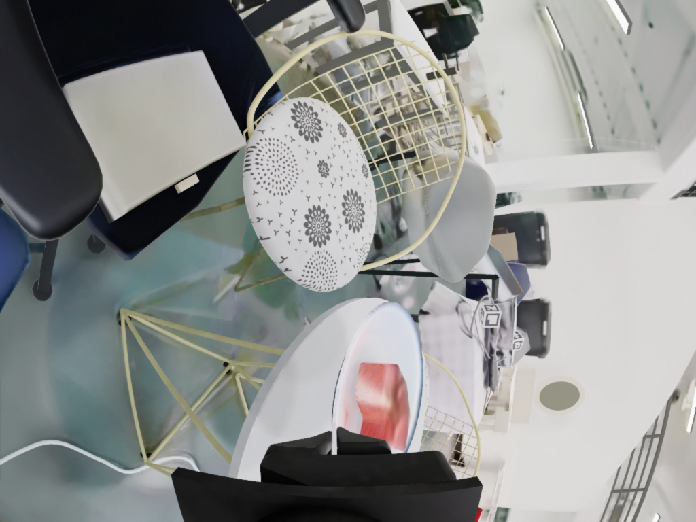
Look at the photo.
[request] How far back from the wire chair near column 298, row 56 is point column 358, row 259 along the optical axis? (in millimetres) Leave out the unit.
[reply] 250
[request] What distance is point column 319, row 268 from the camera at? (in millimetres) Leave out the unit.
[reply] 622
[request] Quick one: depth of the red chunk near column 378, row 380? (in millimetres) Leave out the unit.
[reply] 208
[request] Where along the depth axis is the floral seat cushion near column 306, row 180, counting from the camera? (in millimetres) Leave out the unit.
[reply] 595
[request] What's the spatial distance between the red chunk near column 378, row 380 and the floral seat cushion near column 306, row 180? (in millimetres) Leave out the unit.
[reply] 464
